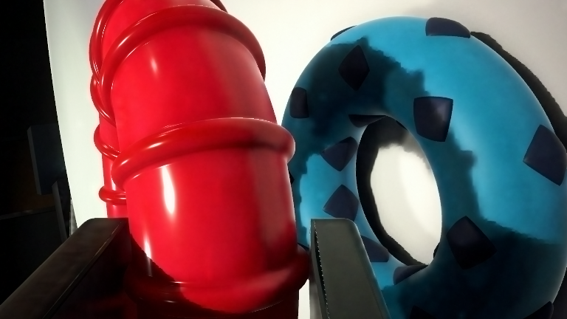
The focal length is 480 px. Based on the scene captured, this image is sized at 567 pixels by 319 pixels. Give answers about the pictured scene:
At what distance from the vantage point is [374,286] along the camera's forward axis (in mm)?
54

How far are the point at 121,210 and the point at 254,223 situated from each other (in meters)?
0.07

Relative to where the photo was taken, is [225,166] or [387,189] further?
[387,189]

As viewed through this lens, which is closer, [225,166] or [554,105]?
[225,166]

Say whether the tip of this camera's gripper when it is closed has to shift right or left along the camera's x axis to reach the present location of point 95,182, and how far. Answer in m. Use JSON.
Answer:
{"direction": "left", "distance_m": 0.223}

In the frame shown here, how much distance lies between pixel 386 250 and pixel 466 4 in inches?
2.96

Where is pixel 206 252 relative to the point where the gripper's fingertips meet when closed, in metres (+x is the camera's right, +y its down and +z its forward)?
(0.000, -0.007, -0.018)

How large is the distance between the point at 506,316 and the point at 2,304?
0.306 feet

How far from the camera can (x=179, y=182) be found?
6.0cm

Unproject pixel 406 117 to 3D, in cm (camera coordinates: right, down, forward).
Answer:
(2.8, -1.0, 11.0)

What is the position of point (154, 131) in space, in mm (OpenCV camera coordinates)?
(-17, -4, 62)

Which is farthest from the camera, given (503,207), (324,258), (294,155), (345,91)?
(294,155)

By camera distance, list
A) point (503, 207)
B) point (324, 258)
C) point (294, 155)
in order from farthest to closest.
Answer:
point (294, 155) → point (503, 207) → point (324, 258)

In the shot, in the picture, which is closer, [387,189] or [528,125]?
[528,125]

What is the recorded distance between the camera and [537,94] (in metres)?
0.11

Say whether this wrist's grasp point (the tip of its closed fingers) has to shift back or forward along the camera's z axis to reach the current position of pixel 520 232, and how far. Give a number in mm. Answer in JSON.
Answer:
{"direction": "forward", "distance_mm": 17}

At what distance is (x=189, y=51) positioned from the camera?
0.217ft

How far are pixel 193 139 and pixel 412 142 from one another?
102mm

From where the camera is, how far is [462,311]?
105 mm

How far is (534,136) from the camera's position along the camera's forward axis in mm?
95

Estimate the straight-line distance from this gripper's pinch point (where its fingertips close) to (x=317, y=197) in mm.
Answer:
80

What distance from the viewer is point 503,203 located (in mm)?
95

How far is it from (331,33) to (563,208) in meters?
0.10

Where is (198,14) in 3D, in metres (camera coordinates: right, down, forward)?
(-0.012, -0.021, 0.069)

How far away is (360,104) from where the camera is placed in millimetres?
127

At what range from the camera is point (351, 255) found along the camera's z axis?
0.06 meters
